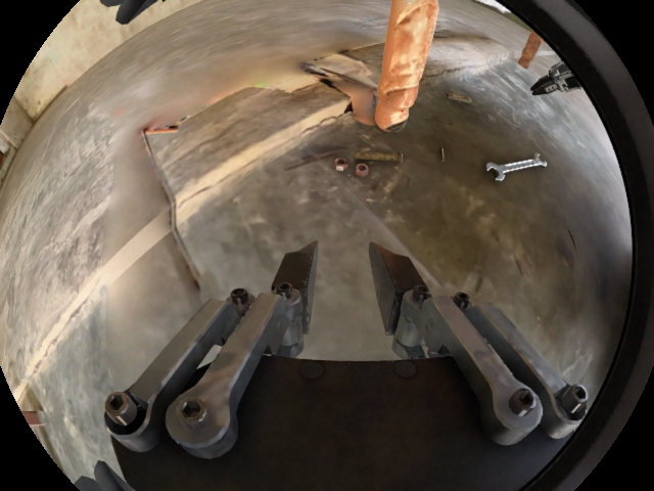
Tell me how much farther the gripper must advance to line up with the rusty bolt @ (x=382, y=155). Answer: 200 mm
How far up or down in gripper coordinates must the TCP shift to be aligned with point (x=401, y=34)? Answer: up 198 mm
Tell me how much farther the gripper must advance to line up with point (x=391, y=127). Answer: 243 mm
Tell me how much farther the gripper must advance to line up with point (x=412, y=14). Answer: 118 mm
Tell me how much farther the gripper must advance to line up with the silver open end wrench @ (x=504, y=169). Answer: 212 mm
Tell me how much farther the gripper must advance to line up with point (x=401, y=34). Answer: 140 mm
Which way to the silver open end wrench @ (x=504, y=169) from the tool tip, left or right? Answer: right
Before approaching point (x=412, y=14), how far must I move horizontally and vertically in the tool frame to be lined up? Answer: right 78 mm; up 216 mm
